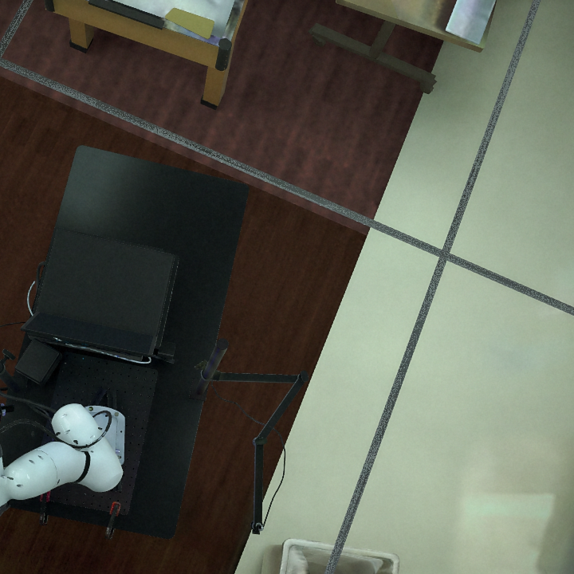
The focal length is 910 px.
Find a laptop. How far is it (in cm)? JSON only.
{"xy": [102, 277], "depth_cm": 280.9}
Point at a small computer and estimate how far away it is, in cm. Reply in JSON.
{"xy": [37, 366], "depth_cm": 282.3}
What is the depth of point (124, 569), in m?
3.533
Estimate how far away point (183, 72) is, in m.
4.091
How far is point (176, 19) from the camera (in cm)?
328.7
